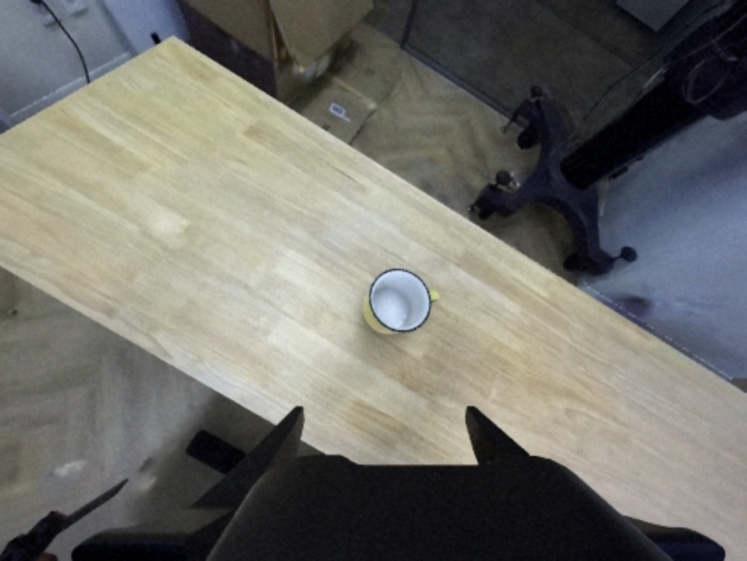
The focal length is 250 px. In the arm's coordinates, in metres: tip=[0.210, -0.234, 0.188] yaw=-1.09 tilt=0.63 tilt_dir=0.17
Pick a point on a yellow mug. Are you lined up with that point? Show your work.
Yellow mug: pixel (388, 303)
Where the gripper would land if lowered straight down: (339, 378)
Error right in the picture ≈ 0.083 m
Error up in the picture ≈ 0.124 m
Picture right, in the arm's axes = (cos(yaw), sin(yaw)) = (cos(-1.09), sin(-1.09)) = (0.462, -0.887)
Picture up, in the arm's axes = (-sin(yaw), cos(yaw)) = (0.887, 0.462)
Move = error right × picture right + error up × picture up = 0.083 × (0.462, -0.887) + 0.124 × (0.887, 0.462) = (0.148, -0.016) m
Target = tip + move = (0.210, -0.234) + (0.148, -0.016) = (0.358, -0.250) m
Distance to move = √(0.148² + (-0.016)²) = 0.149 m
Lined up (within 0.02 m)? 0.149 ≥ 0.02, so no
